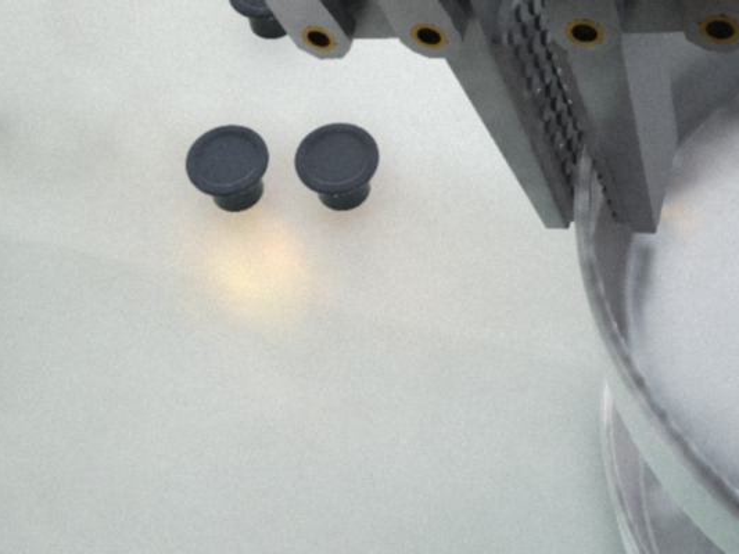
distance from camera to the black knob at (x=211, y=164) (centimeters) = 38.6
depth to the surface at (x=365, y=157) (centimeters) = 38.1
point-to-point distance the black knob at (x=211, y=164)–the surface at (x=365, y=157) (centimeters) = 4.5
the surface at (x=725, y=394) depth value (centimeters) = 25.2
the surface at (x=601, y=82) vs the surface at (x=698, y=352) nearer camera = surface at (x=601, y=82)
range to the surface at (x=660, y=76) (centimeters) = 23.8
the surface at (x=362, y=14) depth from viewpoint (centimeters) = 21.9
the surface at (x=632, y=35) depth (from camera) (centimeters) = 21.4
